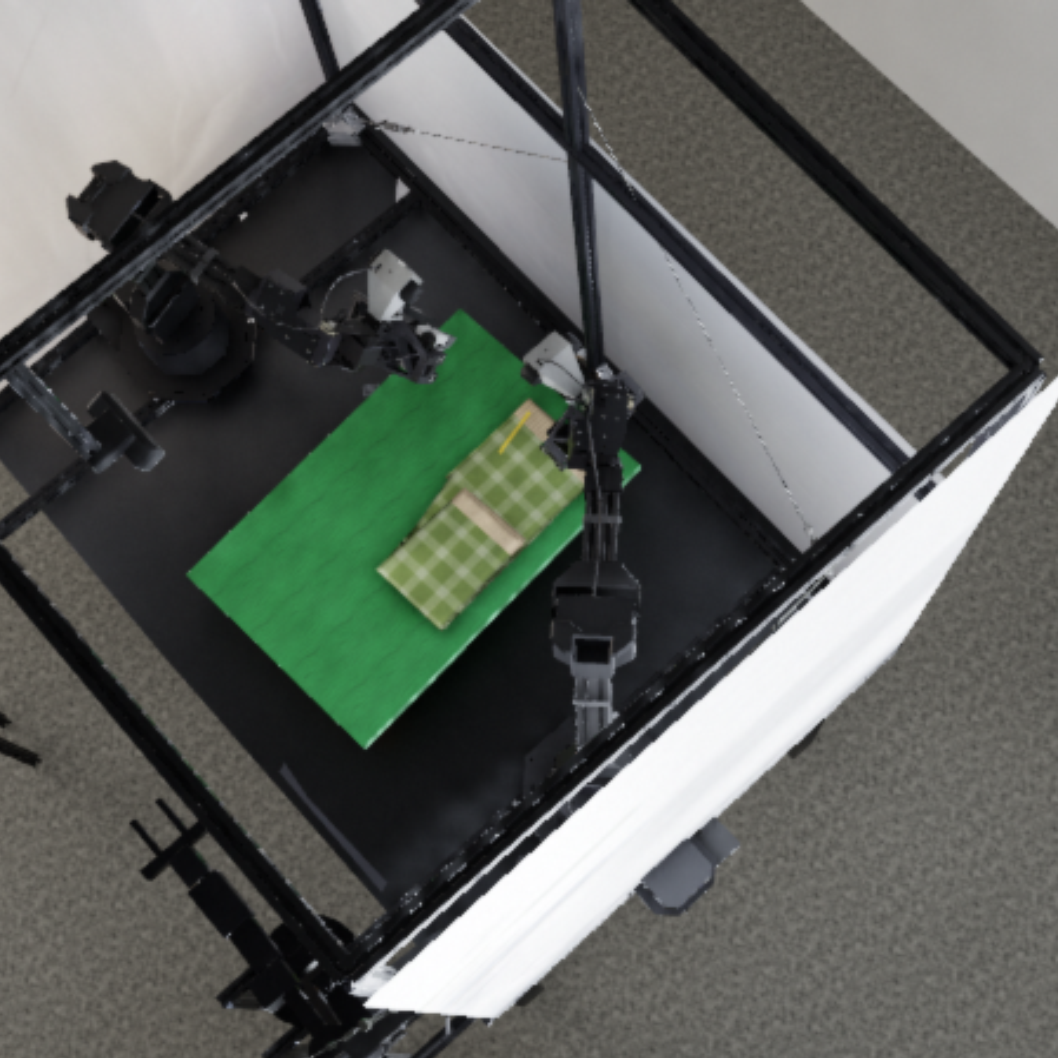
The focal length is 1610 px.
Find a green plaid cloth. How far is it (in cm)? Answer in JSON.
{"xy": [512, 491], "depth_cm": 227.4}
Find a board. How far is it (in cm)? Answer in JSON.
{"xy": [316, 545], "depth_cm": 227.8}
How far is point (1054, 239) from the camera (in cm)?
322.9
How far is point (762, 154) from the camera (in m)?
3.320
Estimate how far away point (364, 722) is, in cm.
220.4
